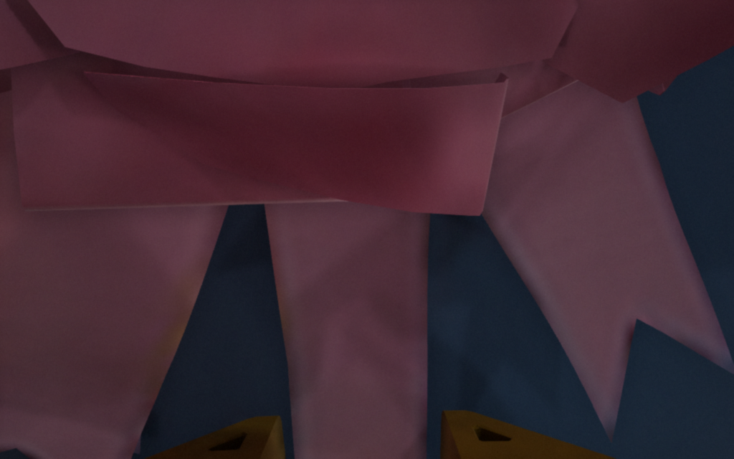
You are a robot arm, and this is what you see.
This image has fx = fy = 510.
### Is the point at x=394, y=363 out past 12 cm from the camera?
no

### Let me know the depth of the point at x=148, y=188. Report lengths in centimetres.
3.9 cm

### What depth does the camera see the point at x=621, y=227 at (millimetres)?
81 mm

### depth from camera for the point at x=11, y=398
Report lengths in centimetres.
7.5 cm

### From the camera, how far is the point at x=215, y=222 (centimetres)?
6.3 cm

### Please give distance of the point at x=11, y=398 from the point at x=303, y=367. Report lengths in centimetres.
4.2 cm

